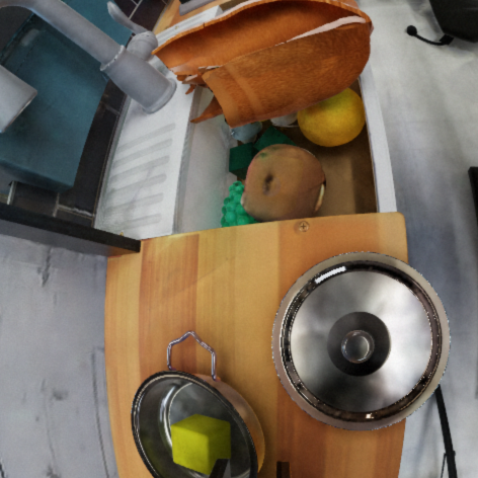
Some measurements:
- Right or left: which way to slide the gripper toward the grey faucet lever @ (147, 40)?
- left
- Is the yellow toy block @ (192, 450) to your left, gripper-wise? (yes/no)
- yes
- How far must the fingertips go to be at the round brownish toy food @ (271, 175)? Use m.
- 0.216 meters
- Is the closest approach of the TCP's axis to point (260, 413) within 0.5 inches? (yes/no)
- no
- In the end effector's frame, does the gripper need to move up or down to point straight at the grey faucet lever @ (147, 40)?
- up
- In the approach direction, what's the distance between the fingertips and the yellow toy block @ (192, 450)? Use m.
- 0.013 meters
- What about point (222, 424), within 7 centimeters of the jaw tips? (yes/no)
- yes
